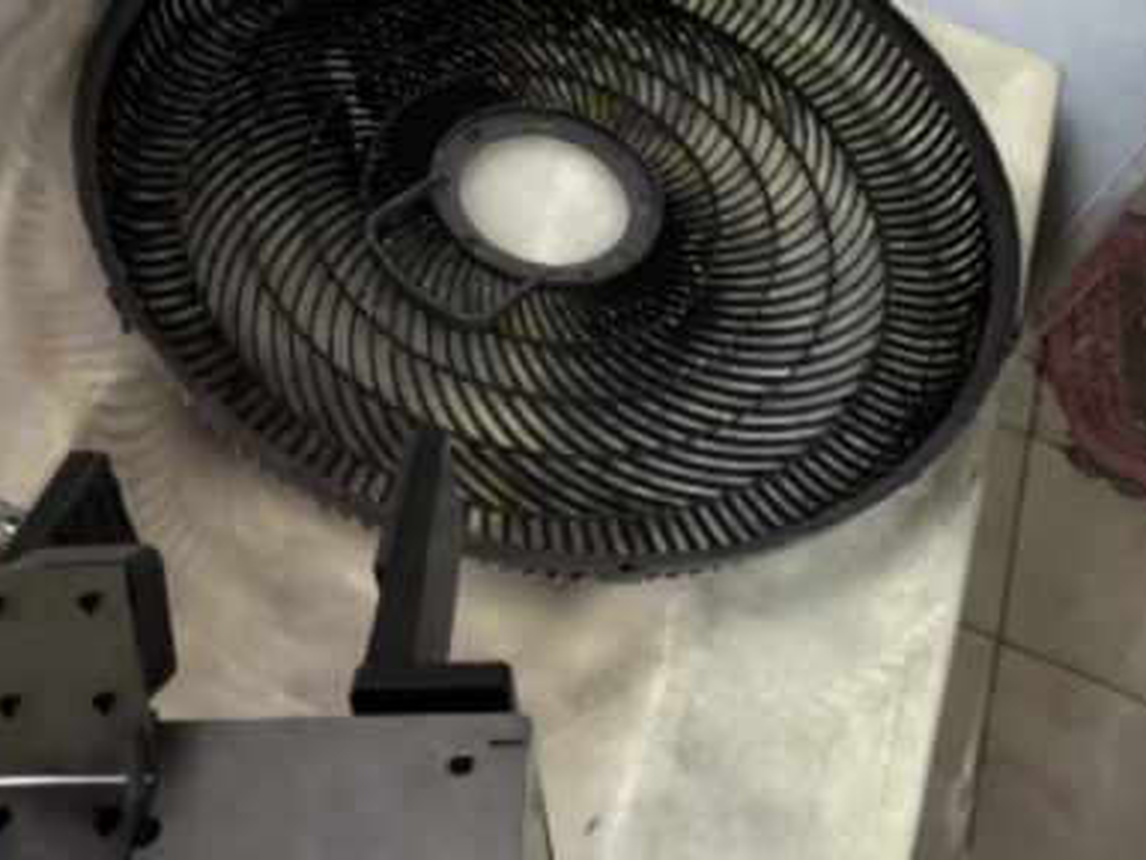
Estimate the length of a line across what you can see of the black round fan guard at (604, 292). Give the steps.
True span ≈ 46.8 cm
Edge pixels: (104, 292), (1020, 292)
Span in the image = 1020 − 104 = 916 px
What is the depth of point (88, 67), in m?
0.641
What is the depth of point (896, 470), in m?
0.585
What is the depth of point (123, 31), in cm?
66.6
